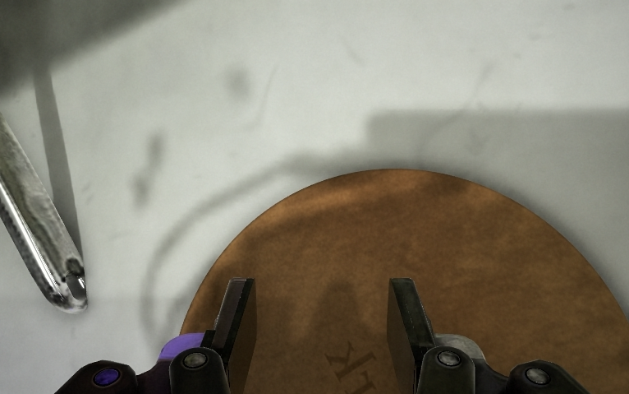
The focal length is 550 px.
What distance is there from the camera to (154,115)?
29.5 cm

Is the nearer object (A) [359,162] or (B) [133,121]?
(A) [359,162]

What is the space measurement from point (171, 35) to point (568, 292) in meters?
0.24

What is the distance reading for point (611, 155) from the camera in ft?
0.69

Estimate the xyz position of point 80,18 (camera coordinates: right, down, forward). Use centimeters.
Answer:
(-14.2, -10.8, 33.5)

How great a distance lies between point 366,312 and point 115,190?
0.15 metres

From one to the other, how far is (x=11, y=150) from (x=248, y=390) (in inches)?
6.61

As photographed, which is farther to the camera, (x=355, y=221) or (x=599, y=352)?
(x=355, y=221)

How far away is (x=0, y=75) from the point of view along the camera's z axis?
0.35 metres

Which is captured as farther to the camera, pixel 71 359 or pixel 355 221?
pixel 71 359

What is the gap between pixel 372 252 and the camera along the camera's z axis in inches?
8.86

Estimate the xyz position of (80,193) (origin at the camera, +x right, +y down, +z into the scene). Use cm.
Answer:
(-12.6, -0.2, 29.9)

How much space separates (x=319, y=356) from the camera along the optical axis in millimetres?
221

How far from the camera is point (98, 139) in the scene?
0.999ft

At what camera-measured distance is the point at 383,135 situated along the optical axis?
24.6 centimetres

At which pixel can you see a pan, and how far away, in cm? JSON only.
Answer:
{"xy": [23, 216], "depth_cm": 26.4}

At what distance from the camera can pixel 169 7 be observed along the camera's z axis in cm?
31.2

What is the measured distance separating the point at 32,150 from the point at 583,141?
0.29 meters
